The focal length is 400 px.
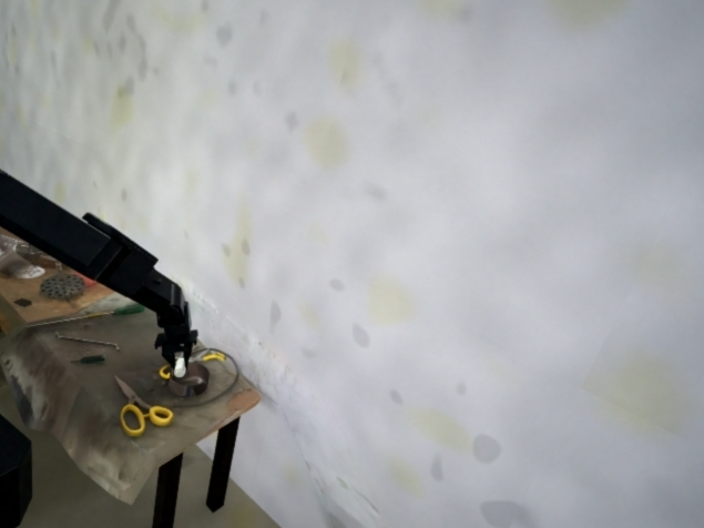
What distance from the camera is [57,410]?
1.054 metres

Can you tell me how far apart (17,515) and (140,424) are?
1.597ft

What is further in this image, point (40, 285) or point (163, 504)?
point (40, 285)

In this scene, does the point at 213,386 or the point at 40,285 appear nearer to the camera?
the point at 213,386

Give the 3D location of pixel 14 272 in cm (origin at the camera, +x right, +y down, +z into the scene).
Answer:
(-123.8, 3.0, 145.3)

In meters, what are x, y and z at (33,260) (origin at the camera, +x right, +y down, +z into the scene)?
(-1.242, -0.015, 1.544)

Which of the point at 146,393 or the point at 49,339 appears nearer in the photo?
the point at 146,393

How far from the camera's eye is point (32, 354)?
3.831 feet

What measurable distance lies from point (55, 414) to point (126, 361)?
20.4cm

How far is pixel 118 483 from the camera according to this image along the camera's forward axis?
35.31 inches

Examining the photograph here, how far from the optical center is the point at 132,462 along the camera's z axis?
0.907 m

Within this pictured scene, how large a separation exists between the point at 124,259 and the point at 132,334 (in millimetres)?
604

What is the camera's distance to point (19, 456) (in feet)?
3.442

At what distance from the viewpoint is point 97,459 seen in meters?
0.940

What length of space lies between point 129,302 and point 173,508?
72.5 centimetres

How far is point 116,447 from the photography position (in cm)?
93.5

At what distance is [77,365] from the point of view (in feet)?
3.648
